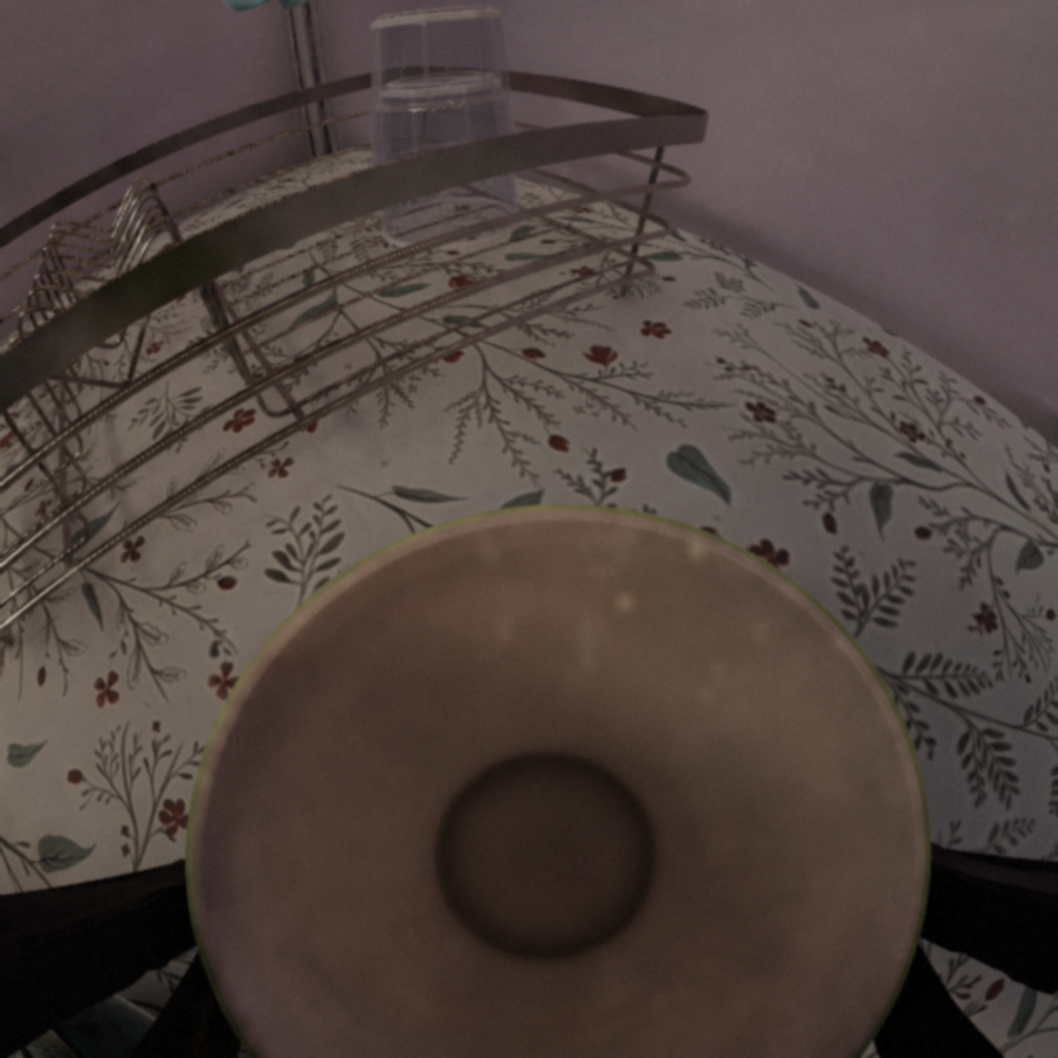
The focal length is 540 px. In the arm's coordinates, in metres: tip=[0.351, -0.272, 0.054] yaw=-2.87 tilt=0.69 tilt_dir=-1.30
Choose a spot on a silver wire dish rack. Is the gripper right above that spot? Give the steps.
Silver wire dish rack: pixel (217, 255)
Where the gripper would land: (546, 883)
Gap right in the image ≈ -0.084 m
Gap up in the image ≈ 0.125 m
Image right, in the arm's axes = (cos(yaw), sin(yaw)) = (cos(-2.87), sin(-2.87)) = (-0.963, -0.268)
Image up, in the arm's axes = (-sin(yaw), cos(yaw)) = (0.268, -0.963)
Move = gap right × image right + gap up × image up = -0.084 × (-0.963, -0.268) + 0.125 × (0.268, -0.963) = (0.114, -0.098) m
Target = tip + move = (0.351, -0.272) + (0.114, -0.098) = (0.465, -0.370) m
Distance to move = √(0.114² + (-0.098)²) = 0.150 m
Lined up (within 0.02 m)? 0.150 ≥ 0.02, so no
